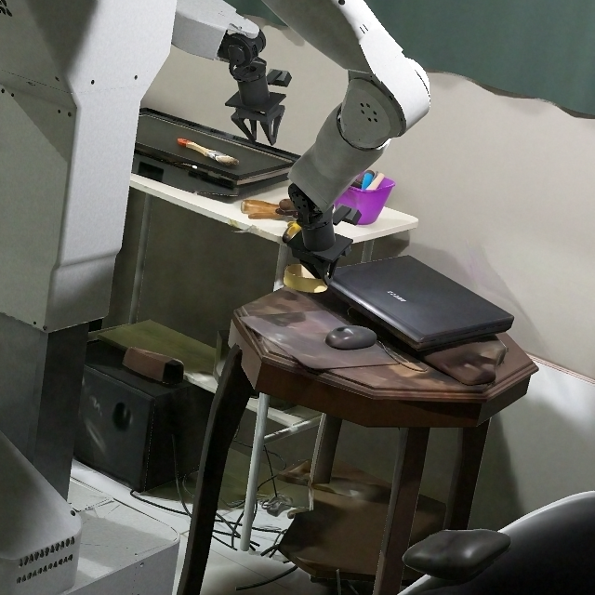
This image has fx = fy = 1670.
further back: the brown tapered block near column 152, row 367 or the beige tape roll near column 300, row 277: The brown tapered block
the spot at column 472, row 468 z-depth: 327cm
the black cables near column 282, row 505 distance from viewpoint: 373cm
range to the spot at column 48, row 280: 276cm
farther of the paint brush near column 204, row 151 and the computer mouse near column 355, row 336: The paint brush
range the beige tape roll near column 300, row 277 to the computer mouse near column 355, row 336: 15cm
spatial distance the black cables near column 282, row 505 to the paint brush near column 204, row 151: 82cm
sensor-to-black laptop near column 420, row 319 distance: 307cm
